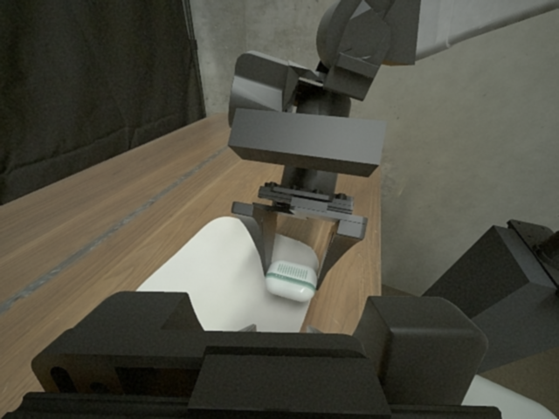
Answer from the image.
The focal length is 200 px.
Question: I want to know how far the white earbud case at (297,282) is from point (12,224). I need it in millimetres. Return JSON.
Answer: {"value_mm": 540}

Question: I want to know how far point (299,48) is from point (230,340). I need it in millimetres. Return JSON.
Answer: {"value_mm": 917}

Question: I want to know how far point (112,24) is from point (200,3). I need it in millimetres. Return JSON.
Answer: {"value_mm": 396}

Question: I want to know how far point (422,143) is from point (254,147). I need it in millimetres. Return JSON.
Answer: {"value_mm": 861}

Question: Could you check which is nearer to the camera, the white earbud case at (297,282) or point (422,143)? Return JSON.
Answer: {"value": "white earbud case at (297,282)"}

